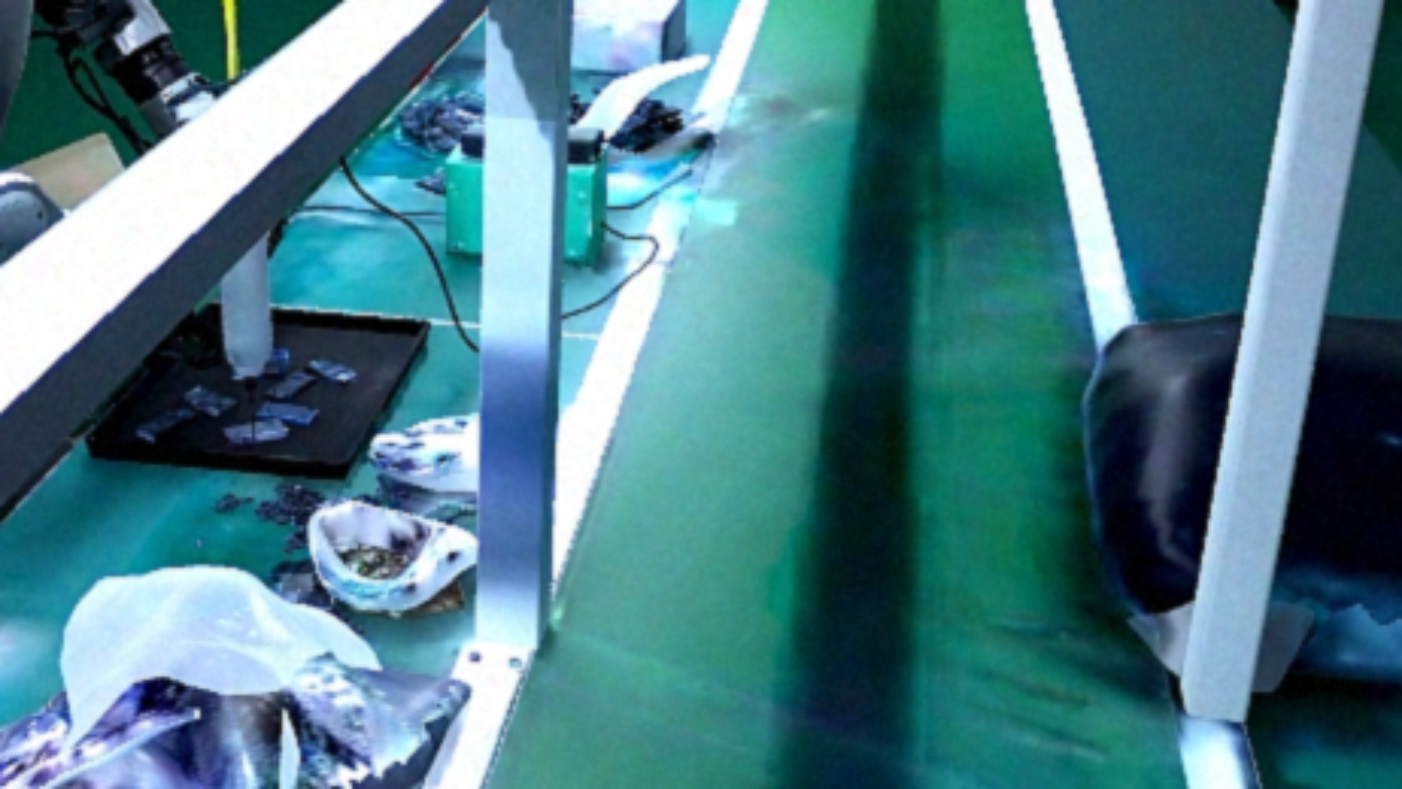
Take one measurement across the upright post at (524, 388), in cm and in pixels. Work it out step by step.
Physical span ≈ 4.4 cm
Opposite edges: (479, 387), (557, 390)
Apparent span = √((557 - 479)² + (390 - 387)²) = 78 px
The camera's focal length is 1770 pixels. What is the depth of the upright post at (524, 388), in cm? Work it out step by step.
Depth = focal length · physical span / apparent span = 1770 · 4.4 / 78 = 99.8 cm
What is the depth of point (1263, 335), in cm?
92.1
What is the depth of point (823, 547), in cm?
117.7
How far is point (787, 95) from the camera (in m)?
2.126
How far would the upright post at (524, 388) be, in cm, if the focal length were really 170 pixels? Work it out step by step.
Depth = focal length · physical span / apparent span = 170 · 4.4 / 78 = 9.6 cm
